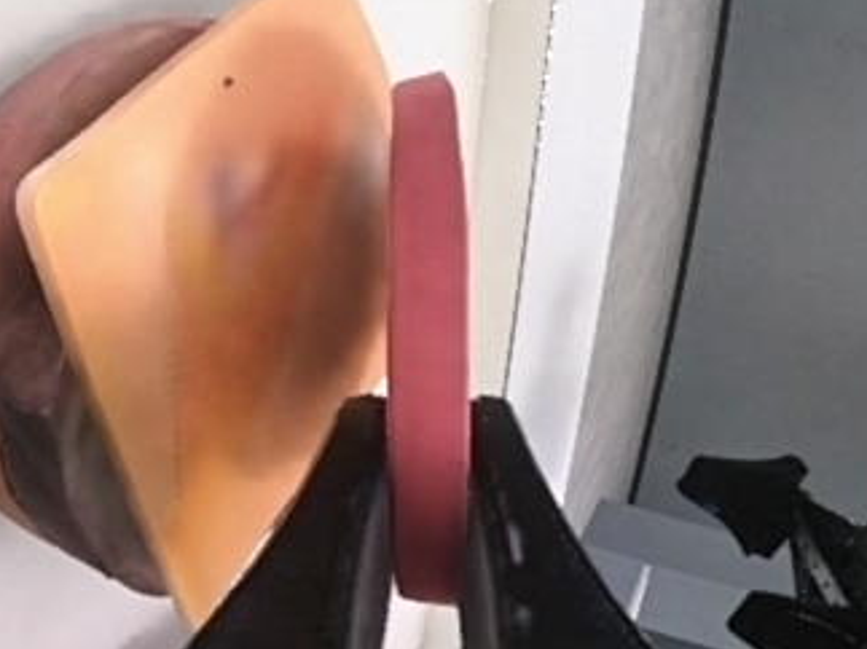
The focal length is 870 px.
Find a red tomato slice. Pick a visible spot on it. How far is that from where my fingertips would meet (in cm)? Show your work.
Where the fingertips would meet: at (423, 447), depth ≈ 11.3 cm
Red tomato slice: at (420, 467), depth ≈ 9.1 cm
Forward = object depth − fingertip depth = 9.1 − 11.3 = -2.2 cm
Right of the fingertips ≈ 0.0 cm
Down from the fingertips ≈ -0.2 cm
Total distance = √(forward² + right² + down²) = √((-2.2)² + 0.0² + (-0.2)²) = 2.2 cm
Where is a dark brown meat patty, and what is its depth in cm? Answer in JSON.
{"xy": [33, 419], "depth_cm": 9.9}
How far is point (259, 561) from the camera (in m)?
0.078
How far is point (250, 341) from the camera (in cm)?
13.6
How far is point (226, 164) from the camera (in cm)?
12.2
